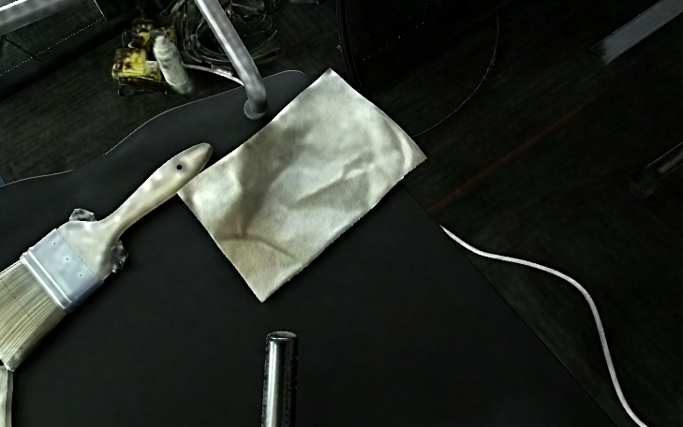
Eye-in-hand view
camera-to-paint brush at 24,310 distance - 11.7 inches.
range to the point at 348,308 - 12.6 inches.
3D dist the paint brush at 24,310 to the wrinkled paper at 356,144 - 10.3 inches.
